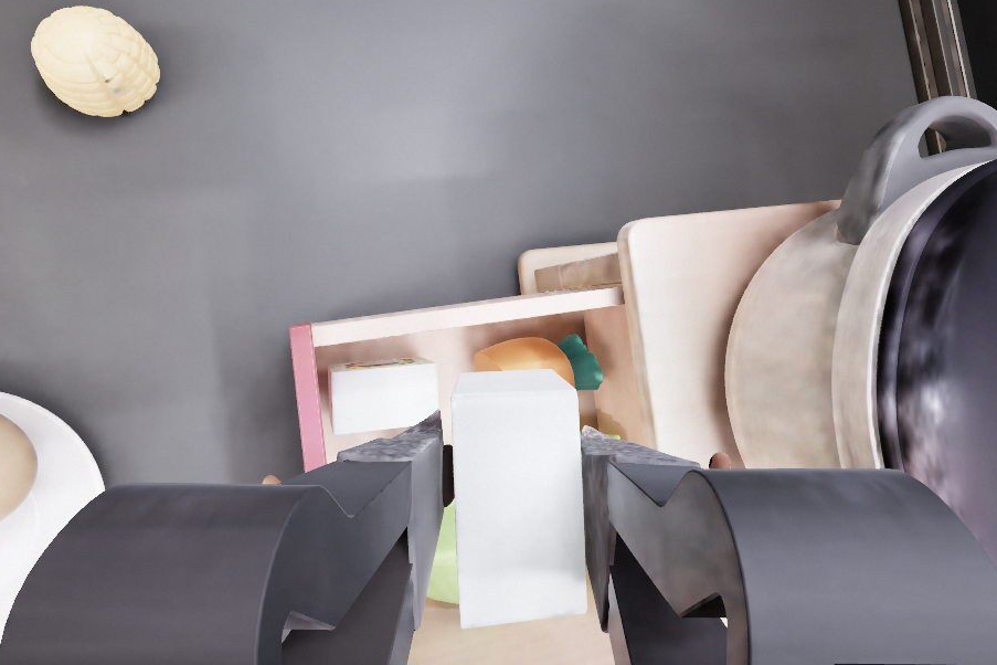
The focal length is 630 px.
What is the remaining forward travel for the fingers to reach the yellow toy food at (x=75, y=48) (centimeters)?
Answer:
9
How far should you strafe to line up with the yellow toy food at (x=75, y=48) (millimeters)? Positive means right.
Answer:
-144
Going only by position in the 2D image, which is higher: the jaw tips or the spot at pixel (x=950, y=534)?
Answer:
the jaw tips
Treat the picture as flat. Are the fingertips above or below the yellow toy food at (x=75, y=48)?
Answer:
below
